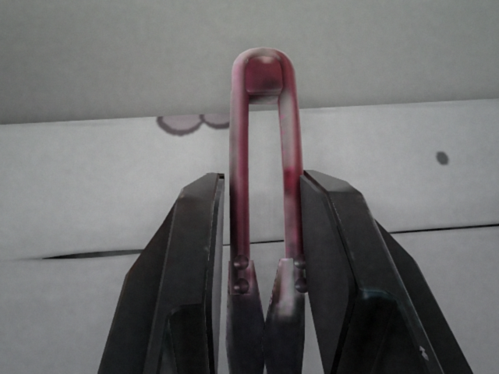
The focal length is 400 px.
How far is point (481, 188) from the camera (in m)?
0.135
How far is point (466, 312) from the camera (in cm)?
12.4
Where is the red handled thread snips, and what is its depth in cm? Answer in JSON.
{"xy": [267, 345], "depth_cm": 9.1}
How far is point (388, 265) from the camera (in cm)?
6.3
